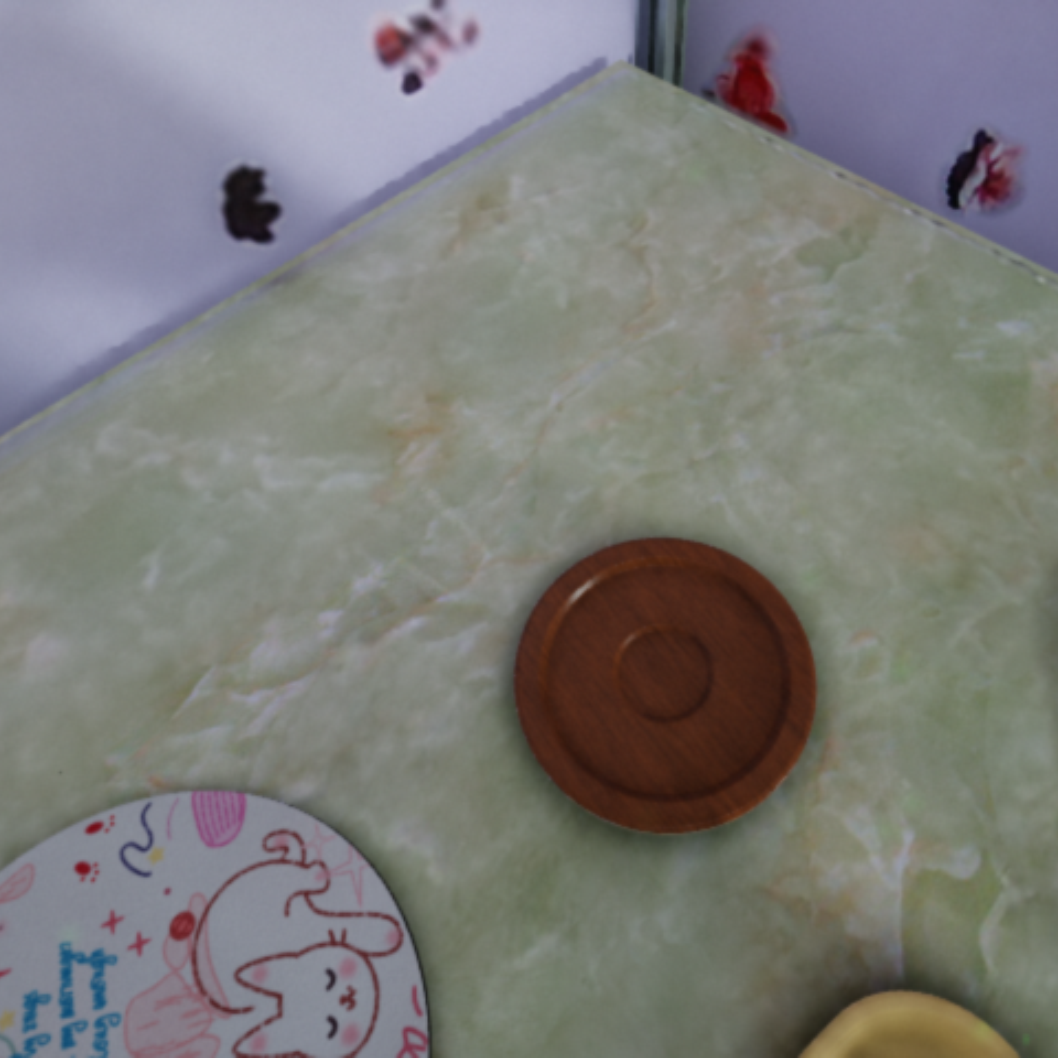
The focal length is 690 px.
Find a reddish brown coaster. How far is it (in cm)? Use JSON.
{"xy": [668, 675], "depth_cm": 25.4}
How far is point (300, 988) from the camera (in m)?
0.217
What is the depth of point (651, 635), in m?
0.262
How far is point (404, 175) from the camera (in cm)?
43.0
